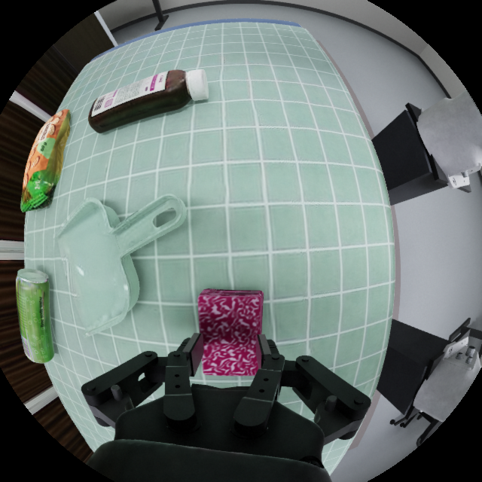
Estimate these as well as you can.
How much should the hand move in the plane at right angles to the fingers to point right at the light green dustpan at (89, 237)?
The offset is 17.3 centimeters to the left and 9.4 centimeters up.
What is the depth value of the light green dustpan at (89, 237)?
Approximately 17.6 centimeters.
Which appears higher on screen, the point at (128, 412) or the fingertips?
The fingertips are higher in the image.
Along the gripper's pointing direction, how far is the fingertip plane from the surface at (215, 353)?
Roughly 1.8 centimeters ahead of the tips.
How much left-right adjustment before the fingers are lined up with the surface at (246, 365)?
Around 1.5 centimeters to the right.
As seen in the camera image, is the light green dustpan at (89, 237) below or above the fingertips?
The light green dustpan at (89, 237) appears above the fingertips in the camera image.
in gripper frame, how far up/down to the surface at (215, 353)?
The up/down move of the end effector in its own frame that lines it up with the surface at (215, 353) is 1.9 centimeters down.
